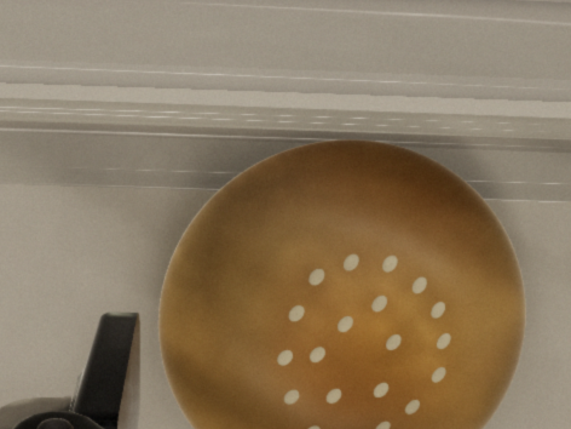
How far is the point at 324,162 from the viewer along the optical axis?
16.2cm

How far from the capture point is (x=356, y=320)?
0.159 metres

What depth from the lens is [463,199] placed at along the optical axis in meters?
0.166

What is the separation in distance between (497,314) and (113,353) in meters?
0.072

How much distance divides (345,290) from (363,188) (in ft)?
0.060

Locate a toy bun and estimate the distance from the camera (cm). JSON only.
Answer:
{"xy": [278, 349], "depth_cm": 15.9}

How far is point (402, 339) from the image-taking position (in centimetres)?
16.1

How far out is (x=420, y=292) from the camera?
16.0 centimetres

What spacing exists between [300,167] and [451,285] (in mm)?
34

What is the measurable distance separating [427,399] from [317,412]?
0.067 feet

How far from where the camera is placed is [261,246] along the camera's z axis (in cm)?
15.8

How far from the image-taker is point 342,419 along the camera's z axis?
6.44 inches

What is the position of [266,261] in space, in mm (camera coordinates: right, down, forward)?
(-3, 8, 158)

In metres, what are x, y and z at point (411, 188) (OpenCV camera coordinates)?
(0.023, -0.005, 0.162)

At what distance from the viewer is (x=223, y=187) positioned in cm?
16.8
